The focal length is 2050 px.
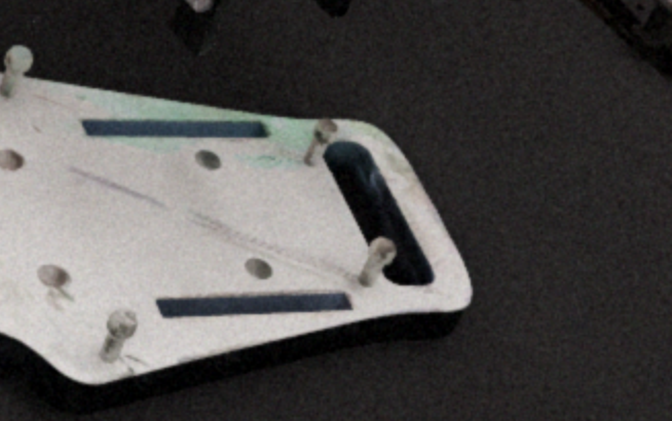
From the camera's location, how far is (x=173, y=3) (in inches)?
42.36

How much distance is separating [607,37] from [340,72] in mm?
203

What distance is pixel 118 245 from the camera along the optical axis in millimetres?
897

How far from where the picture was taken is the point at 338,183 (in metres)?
1.018

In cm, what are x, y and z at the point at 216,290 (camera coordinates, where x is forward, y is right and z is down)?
(90.0, -5.2, 3.5)

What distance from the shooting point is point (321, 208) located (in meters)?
0.967

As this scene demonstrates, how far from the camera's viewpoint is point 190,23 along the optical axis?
94.3 centimetres

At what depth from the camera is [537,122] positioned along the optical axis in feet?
3.674

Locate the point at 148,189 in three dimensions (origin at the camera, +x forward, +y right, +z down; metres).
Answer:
(0.931, -0.085, -0.009)

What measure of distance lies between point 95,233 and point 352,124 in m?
0.177

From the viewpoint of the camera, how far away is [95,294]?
87.0cm

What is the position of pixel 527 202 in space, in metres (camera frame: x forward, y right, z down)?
(1.064, 0.099, -0.004)

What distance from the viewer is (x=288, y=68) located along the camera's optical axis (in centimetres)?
107.1

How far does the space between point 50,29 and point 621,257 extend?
12.37 inches

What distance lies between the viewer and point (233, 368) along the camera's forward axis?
2.916 ft

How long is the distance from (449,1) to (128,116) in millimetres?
278
